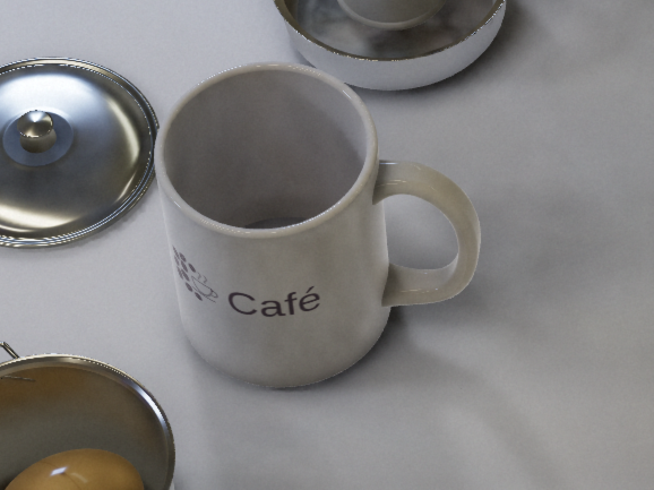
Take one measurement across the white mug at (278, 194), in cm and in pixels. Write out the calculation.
True span ≈ 12.1 cm
Edge pixels: (201, 80), (377, 340)
Apparent span = √((377 − 201)² + (340 − 80)²) = 314 px
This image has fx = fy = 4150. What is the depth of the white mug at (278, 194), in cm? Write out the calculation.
Depth = focal length × true span / apparent span = 4150 × 12.1 / 314 = 159.9 cm
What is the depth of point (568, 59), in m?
1.65
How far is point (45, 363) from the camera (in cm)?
150.4
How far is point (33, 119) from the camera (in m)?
1.64
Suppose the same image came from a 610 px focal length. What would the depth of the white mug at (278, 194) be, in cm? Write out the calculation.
Depth = focal length × true span / apparent span = 610 × 12.1 / 314 = 23.5 cm
